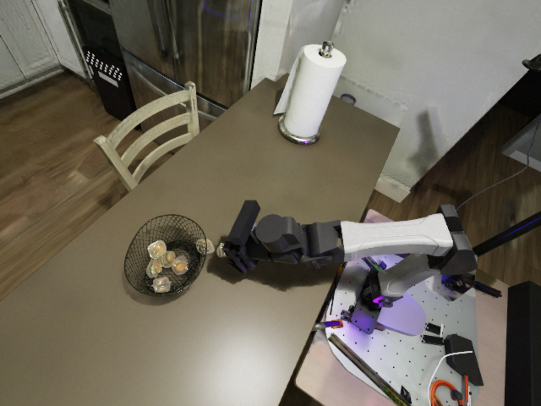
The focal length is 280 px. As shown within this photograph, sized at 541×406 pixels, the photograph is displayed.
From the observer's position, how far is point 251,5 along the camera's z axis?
104.8 centimetres

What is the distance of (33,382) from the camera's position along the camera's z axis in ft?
1.824

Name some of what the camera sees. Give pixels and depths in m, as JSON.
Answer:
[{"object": "white paper towel roll", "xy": [313, 71], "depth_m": 0.853}, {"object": "black wire mesh basket", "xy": [149, 289], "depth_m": 0.686}, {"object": "cream wooden chair", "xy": [106, 150], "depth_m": 0.883}, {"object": "power brick", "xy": [469, 360], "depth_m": 0.805}]

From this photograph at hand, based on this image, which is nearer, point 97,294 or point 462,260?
point 462,260

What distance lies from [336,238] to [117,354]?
1.743 feet

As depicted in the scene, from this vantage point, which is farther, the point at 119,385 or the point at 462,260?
the point at 119,385

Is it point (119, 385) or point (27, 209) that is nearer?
point (119, 385)

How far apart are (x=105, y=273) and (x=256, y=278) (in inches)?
14.88

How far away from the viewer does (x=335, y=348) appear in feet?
2.591

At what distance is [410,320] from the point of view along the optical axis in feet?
2.788

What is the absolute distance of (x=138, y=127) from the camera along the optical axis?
213.7 cm

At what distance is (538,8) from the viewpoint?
1182 mm

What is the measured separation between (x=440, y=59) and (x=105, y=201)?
2.124 m

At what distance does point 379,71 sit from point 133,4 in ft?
4.420

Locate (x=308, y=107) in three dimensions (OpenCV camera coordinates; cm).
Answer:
(13.1, -32.4, 95.2)

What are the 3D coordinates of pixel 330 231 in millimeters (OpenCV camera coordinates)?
(114, 53, 527)

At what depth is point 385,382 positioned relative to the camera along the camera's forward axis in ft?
2.447

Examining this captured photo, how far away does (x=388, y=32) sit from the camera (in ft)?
4.969
